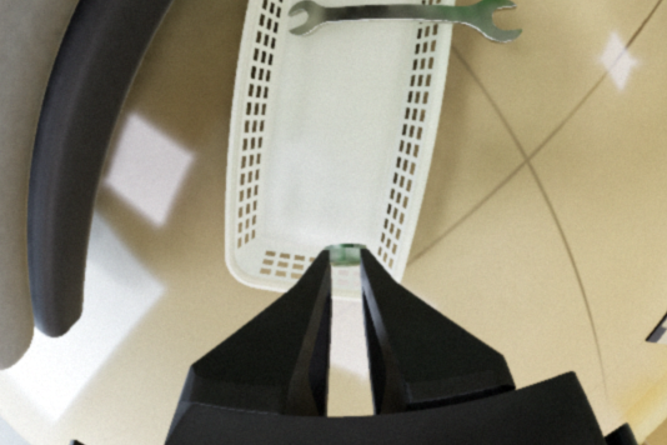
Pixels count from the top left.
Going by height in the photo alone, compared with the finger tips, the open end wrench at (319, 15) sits higher.
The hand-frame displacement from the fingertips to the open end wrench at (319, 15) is 0.016m to the left, 0.103m up and 0.133m forward.
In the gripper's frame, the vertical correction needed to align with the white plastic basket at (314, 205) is 0.045m down.
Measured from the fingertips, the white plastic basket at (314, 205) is 0.131m away.
